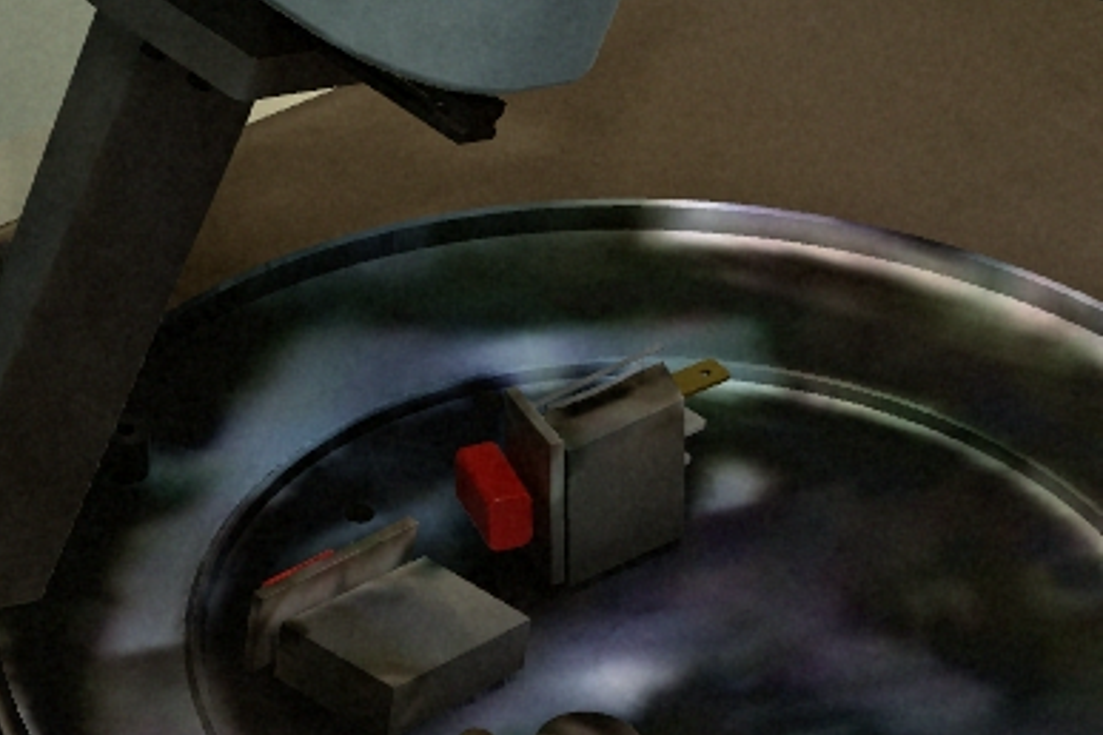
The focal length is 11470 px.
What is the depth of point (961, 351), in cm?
165.7
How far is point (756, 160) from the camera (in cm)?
170.2
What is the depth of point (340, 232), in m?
1.69
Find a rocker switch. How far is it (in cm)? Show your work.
Location: (323, 636)
Endpoints: (336, 551), (427, 718)
Size in the image = √((427 - 336)² + (718 - 551)²) = 190 px
Real size ≈ 2.7 cm
Distance = focal length × real size / size in the image = 11470 × 2.7 / 190 = 163.0 cm
